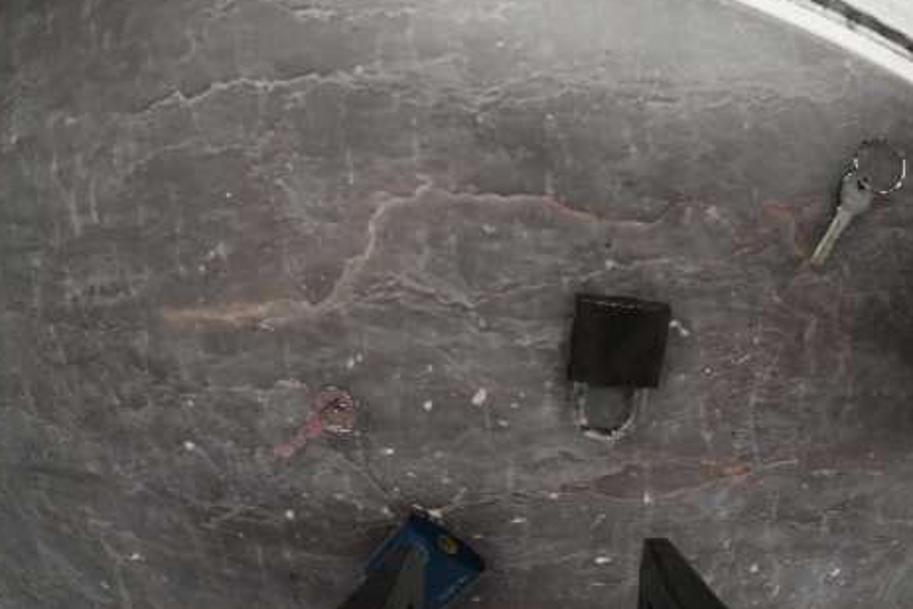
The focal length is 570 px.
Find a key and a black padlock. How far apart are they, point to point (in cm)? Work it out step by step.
Key: at (324, 403), depth ≈ 19.8 cm
Black padlock: at (604, 357), depth ≈ 18.4 cm
Gap across the image ≈ 10.3 cm
Depth gap = 19.8 - 18.4 = 1.4 cm
Distance = √(gap across the image² + depth gap²) = √(10.3² + 1.4²) = 10.4 cm
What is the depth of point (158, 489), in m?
0.212
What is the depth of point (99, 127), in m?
0.171
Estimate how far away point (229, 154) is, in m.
0.177
